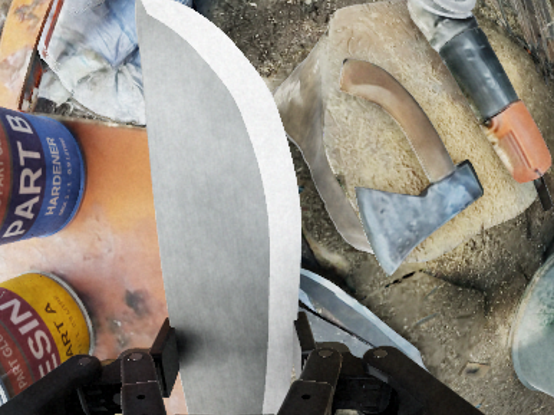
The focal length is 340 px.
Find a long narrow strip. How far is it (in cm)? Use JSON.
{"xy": [536, 29], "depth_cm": 46.2}
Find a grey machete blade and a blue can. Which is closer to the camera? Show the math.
Grey machete blade: at (226, 188), depth ≈ 13.4 cm
Blue can: at (9, 198), depth ≈ 16.0 cm
Comparison: 13.4 < 16.0
Answer: grey machete blade
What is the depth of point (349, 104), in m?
0.329
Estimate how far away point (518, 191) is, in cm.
30.2
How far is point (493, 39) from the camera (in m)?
0.487
